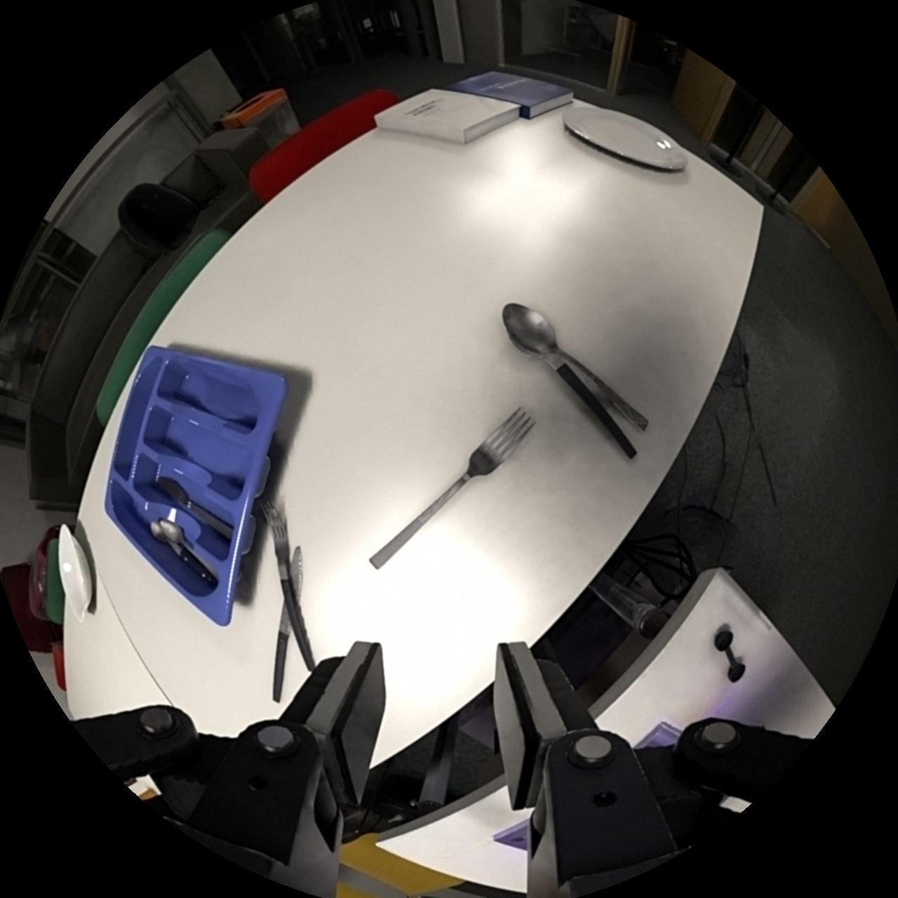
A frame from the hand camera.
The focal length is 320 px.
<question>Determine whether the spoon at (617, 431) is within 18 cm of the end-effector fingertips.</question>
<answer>no</answer>
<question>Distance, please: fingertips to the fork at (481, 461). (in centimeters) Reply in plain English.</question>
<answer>Straight-line range from the fingertips to the fork at (481, 461): 22.6 cm.</answer>
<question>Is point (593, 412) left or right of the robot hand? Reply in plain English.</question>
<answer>In this image, point (593, 412) sits on the gripper's right.</answer>
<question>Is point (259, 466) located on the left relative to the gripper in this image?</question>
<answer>yes</answer>
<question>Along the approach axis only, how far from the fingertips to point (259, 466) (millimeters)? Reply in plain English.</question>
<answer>The axial distance from the jaws to point (259, 466) is 196 mm.</answer>
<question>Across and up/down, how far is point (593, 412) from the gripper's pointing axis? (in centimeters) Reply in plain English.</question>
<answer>The alignment correction needed for point (593, 412) in gripper coordinates is 13.8 cm right and 11.6 cm up.</answer>
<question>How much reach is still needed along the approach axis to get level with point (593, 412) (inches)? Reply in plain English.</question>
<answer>Only counting the approach direction, point (593, 412) is forward of the fingertip plane by 7.9 in.</answer>
